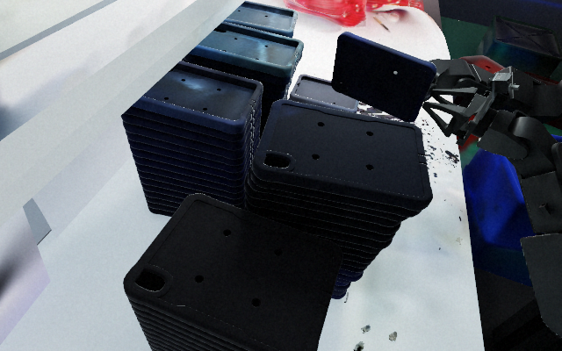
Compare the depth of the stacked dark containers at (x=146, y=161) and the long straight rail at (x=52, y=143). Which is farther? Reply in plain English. Of the stacked dark containers at (x=146, y=161) and the long straight rail at (x=52, y=143), the camera is farther from the stacked dark containers.
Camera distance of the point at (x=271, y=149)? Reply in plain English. The point at (x=271, y=149) has a depth from the camera of 42.4cm.
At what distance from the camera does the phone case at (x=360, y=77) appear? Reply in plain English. The depth at the phone case at (x=360, y=77) is 76.5cm.
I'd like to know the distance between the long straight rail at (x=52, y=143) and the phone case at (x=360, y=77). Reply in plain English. The distance separating the long straight rail at (x=52, y=143) and the phone case at (x=360, y=77) is roughly 64.0cm.
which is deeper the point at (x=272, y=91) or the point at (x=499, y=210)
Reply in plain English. As for the point at (x=272, y=91) and the point at (x=499, y=210), the farther away is the point at (x=499, y=210).
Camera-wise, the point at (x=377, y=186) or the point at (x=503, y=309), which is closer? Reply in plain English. Checking the point at (x=377, y=186) against the point at (x=503, y=309), the one with less depth is the point at (x=377, y=186).
